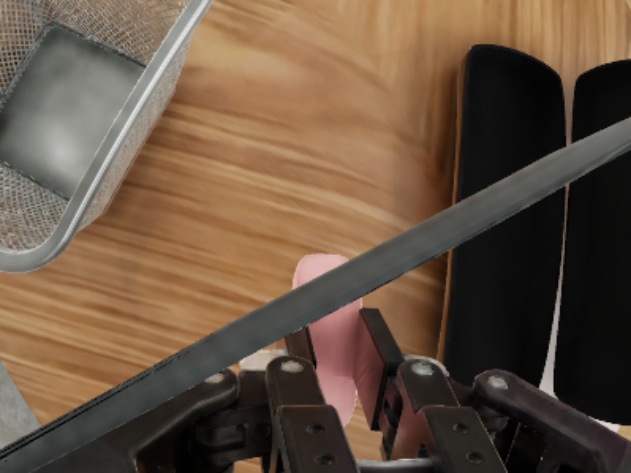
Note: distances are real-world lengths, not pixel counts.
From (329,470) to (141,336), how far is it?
0.536ft

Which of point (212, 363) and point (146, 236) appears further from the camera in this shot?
point (146, 236)

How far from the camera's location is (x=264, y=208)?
235mm

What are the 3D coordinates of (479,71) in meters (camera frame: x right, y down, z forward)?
(0.079, -0.078, 0.245)

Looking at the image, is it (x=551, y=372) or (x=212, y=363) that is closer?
(x=212, y=363)

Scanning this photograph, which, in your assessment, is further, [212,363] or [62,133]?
[62,133]

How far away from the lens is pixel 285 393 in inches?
4.36

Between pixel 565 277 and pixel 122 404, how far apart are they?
0.257 meters

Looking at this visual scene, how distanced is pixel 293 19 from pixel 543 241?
0.519 feet

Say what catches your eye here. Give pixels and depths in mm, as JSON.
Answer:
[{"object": "grey mesh penholder", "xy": [81, 79], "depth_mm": 218}]

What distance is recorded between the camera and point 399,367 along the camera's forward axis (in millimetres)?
129

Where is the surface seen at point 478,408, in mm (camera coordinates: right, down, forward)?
(40, 41, 123)

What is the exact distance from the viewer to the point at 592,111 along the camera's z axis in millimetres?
244

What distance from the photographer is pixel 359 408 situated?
244mm

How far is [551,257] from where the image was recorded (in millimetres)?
250

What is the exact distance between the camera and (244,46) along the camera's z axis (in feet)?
0.766

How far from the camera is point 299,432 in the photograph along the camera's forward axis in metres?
0.092

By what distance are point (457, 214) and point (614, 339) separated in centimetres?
24.1
